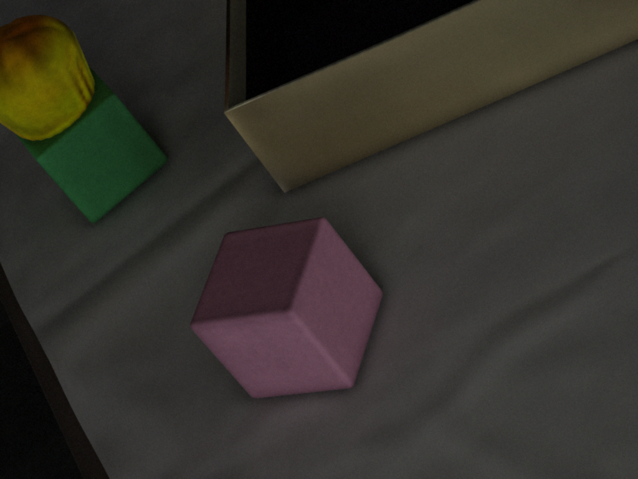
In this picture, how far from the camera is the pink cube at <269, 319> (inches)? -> Close to 39.2 inches.
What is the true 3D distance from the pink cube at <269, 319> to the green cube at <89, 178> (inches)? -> Best guess: 10.3 inches.
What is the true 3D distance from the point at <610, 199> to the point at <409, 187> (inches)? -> Around 5.1 inches, point to point.
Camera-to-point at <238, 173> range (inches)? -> About 47.1 inches from the camera.
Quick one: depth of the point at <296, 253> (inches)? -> The camera is 39.9 inches from the point at <296, 253>.
